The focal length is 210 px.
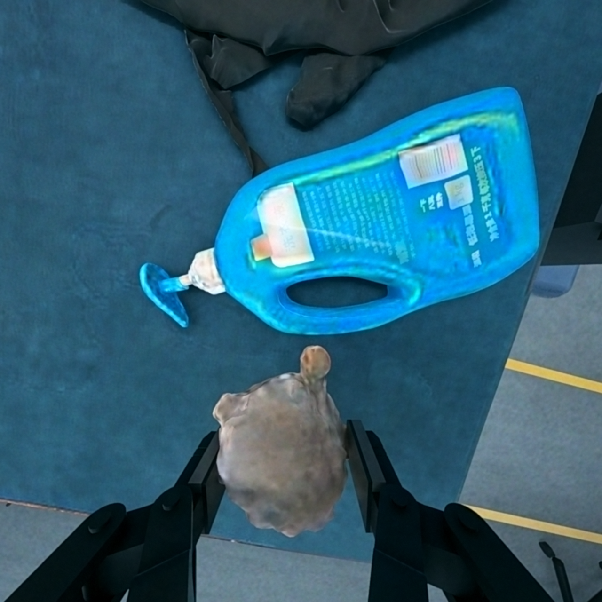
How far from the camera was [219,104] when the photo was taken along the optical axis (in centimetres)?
16.7

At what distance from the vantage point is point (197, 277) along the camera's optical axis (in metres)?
0.161

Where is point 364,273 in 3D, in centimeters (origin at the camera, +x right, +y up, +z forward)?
(4.5, 1.9, 15.2)

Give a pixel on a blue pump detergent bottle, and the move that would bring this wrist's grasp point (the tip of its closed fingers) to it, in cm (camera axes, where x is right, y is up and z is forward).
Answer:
(434,171), offset (9.0, 15.6, 2.2)

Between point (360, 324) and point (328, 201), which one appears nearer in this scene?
point (328, 201)

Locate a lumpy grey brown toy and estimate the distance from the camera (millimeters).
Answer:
(268,438), 83 millimeters

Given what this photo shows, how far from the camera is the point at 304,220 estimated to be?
0.141 m

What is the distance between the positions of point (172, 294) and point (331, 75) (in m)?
0.216

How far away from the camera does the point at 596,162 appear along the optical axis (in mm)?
208

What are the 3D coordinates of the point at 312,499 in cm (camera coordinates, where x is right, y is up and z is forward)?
(0.4, -7.7, 8.4)

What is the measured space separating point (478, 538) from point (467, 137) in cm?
19.3

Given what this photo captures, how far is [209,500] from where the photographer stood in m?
0.082

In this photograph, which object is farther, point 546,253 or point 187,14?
point 546,253

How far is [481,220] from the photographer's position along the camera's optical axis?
0.141m

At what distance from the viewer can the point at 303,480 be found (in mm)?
83

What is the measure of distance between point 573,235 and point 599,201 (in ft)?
0.156

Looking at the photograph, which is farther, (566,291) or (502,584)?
(566,291)

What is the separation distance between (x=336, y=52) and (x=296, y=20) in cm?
3.5

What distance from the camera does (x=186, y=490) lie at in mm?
75
